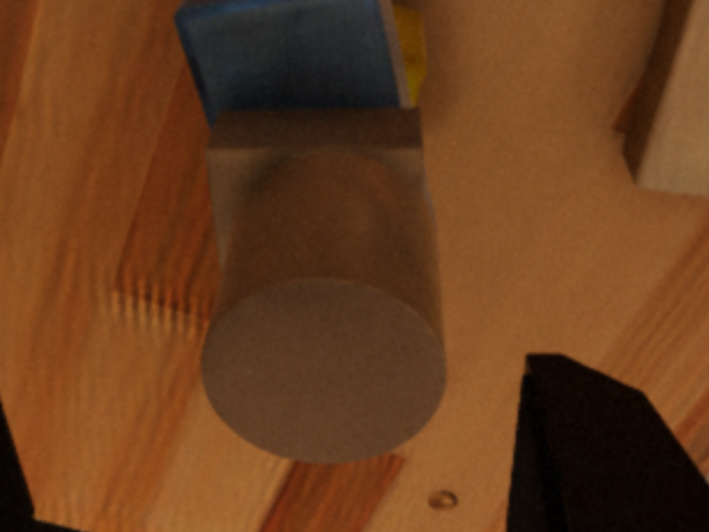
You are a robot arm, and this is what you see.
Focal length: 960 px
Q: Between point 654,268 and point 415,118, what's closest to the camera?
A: point 415,118
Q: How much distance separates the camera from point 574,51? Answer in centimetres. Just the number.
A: 19.8
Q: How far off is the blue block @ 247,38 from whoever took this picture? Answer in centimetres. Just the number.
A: 13.6
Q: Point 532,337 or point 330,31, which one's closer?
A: point 330,31
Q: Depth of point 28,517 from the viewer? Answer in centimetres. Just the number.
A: 10.2
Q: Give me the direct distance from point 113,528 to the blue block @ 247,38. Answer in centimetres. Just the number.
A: 19.5
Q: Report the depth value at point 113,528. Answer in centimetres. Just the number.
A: 28.8
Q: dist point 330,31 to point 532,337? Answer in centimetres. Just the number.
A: 12.8
